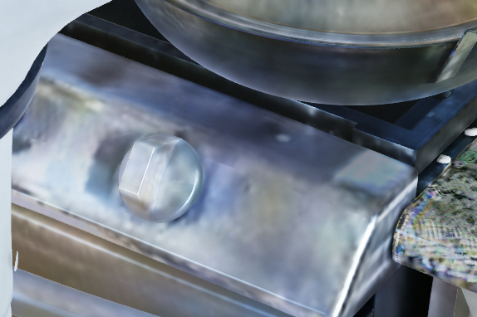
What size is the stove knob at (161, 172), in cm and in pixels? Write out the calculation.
True size ≈ 4.9 cm
Edges: (145, 220), (174, 136)
Size in the image = sqrt((174 - 145)^2 + (220 - 136)^2) = 89 px
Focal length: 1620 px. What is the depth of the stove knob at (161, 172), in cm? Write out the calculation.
Distance = focal length * true size / size in the image = 1620 * 4.9 / 89 = 89.2 cm
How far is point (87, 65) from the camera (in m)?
0.96
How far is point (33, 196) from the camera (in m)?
0.93
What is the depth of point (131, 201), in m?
0.88
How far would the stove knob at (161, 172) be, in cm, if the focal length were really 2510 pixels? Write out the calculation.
Distance = focal length * true size / size in the image = 2510 * 4.9 / 89 = 138.2 cm
